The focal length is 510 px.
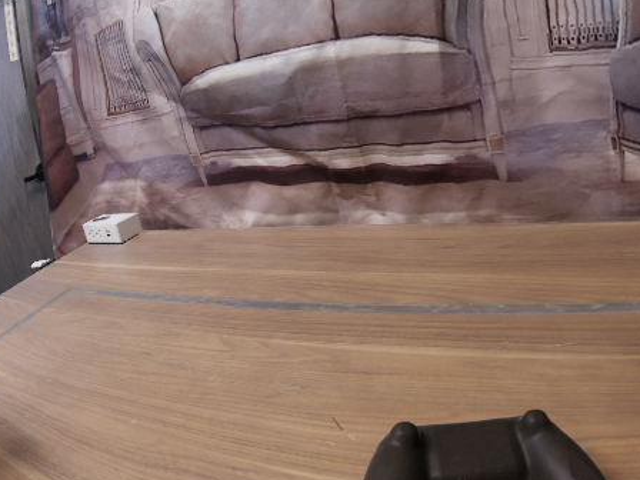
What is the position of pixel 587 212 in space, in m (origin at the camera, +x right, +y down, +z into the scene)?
(0.406, -0.042, 0.699)

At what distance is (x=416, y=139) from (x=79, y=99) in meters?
0.812

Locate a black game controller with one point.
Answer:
(412, 457)

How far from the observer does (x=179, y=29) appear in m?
0.837

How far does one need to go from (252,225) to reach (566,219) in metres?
0.590

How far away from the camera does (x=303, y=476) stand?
375 mm

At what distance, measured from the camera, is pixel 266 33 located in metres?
0.761

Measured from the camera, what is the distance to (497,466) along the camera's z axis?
28.6cm

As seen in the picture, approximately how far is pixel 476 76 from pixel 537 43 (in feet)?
0.349

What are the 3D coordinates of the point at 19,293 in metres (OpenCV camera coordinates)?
(-0.629, 0.109, 0.934)

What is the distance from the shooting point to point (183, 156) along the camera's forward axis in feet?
3.390

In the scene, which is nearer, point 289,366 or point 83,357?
point 289,366

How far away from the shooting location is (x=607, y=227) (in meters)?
0.653

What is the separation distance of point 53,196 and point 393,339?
1.101 m

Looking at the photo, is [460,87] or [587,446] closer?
[587,446]

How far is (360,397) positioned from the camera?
1.479 ft

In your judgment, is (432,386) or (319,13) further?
(319,13)

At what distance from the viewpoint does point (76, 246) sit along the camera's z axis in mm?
1279
